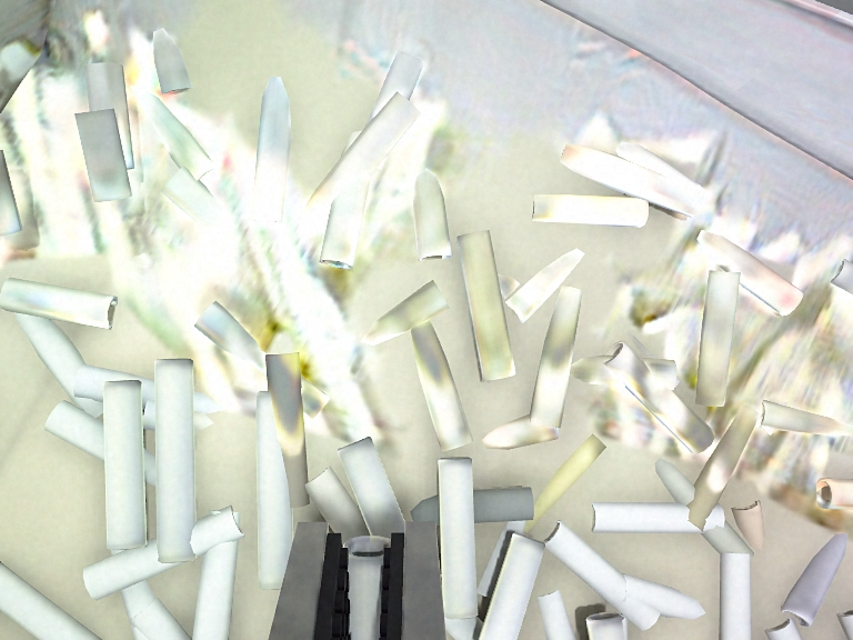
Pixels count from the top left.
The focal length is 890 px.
(1) From the wrist camera view, how far is the white sleeve at x=222, y=567 from the fingertips?
(A) 5.8 cm (B) 8.9 cm
Solution: A
(2) Give the distance from the end effector fingertips to the loose white sleeve at x=120, y=530.
(A) 6.8 cm (B) 14.3 cm (C) 30.1 cm
Solution: A
